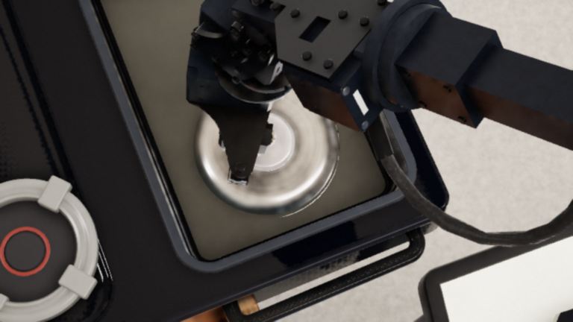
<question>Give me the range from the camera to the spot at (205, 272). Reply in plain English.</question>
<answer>From the lens, the spot at (205, 272) is about 608 millimetres away.</answer>
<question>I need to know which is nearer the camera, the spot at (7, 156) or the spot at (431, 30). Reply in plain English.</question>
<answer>Of the spot at (7, 156) and the spot at (431, 30), the camera is closer to the spot at (431, 30).</answer>
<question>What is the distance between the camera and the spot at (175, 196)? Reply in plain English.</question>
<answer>The range from the camera to the spot at (175, 196) is 657 millimetres.</answer>
